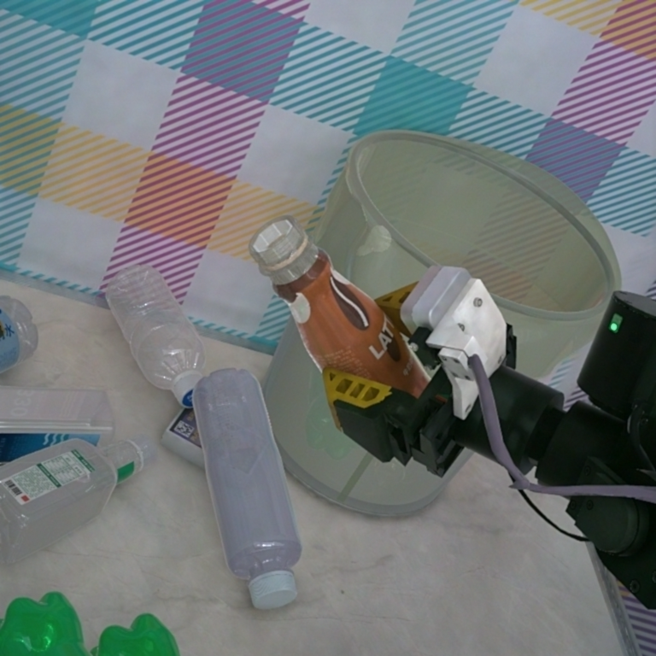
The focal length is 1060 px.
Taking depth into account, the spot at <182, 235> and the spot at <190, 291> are 7 cm apart.
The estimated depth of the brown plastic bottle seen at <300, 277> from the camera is 65 cm.
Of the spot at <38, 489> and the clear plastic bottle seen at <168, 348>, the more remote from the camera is the clear plastic bottle seen at <168, 348>.
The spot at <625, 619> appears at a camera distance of 112 cm.
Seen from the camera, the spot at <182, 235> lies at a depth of 108 cm.
